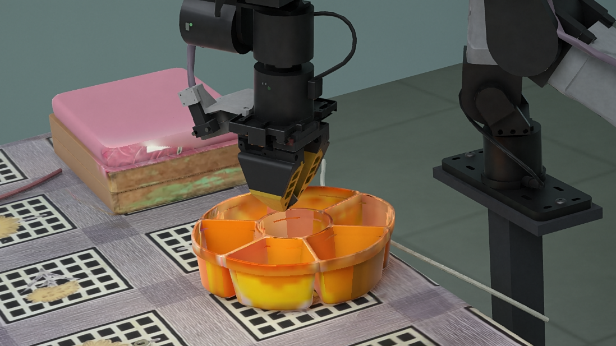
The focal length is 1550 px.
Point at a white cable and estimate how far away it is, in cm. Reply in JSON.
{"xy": [477, 284], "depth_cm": 161.2}
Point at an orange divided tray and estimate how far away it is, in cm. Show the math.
Position in the image: (299, 261)
Edge pixels: (197, 260), (390, 237)
Span in the image = sqrt((390 - 197)**2 + (260 - 237)**2) = 194 px
Real span ~ 18.8 cm
Depth = focal length * real span / span in the image = 1550 * 18.8 / 194 = 150.2 cm
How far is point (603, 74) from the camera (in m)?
1.268
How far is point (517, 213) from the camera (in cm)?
161.2
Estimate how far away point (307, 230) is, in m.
1.574
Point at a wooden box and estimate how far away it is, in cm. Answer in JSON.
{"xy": [122, 180], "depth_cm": 171.7}
